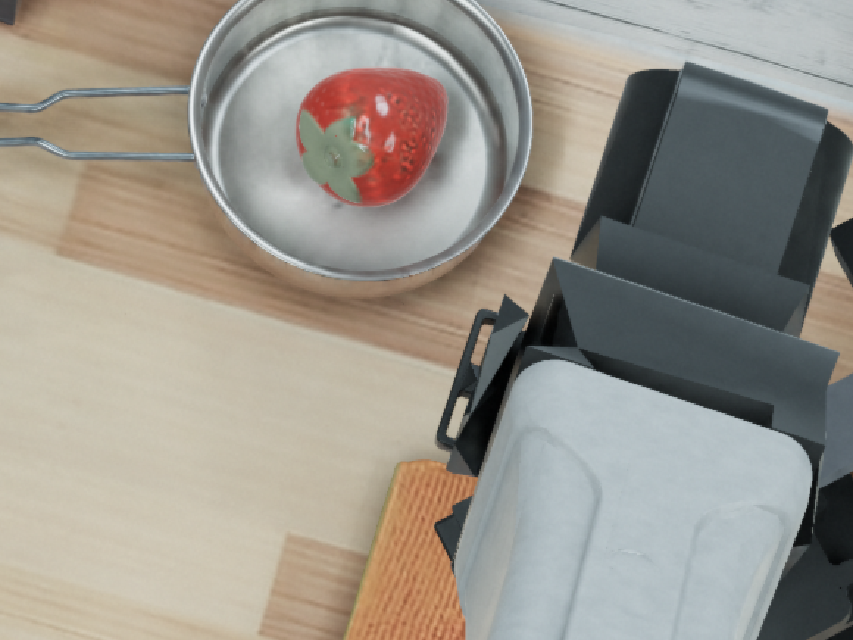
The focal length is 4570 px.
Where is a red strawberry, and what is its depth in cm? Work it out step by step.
Location: (386, 156)
Opposite edges: (295, 137), (440, 137)
Span in pixels = 440 − 295 = 145 px
Actual span ≈ 4.1 cm
Depth = focal length × actual span / span in pixels = 4570 × 4.1 / 145 = 129.2 cm
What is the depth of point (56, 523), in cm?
125.9
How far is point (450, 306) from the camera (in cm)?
129.7
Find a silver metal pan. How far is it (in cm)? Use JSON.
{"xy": [250, 165], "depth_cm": 130.4}
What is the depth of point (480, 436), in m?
1.010
